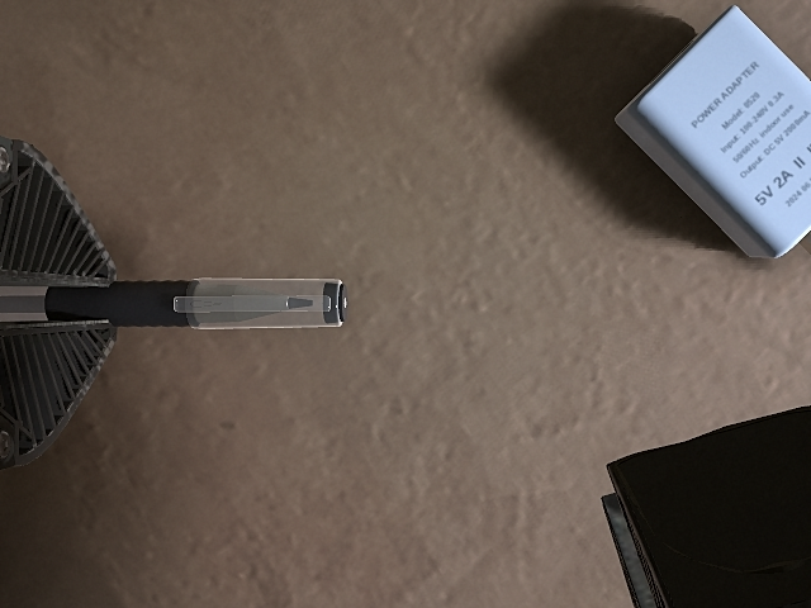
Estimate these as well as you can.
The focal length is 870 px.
Where is the white wall charger relative to my fingertips, in my own frame?
right 152 mm, then up 31 mm, then forward 16 mm

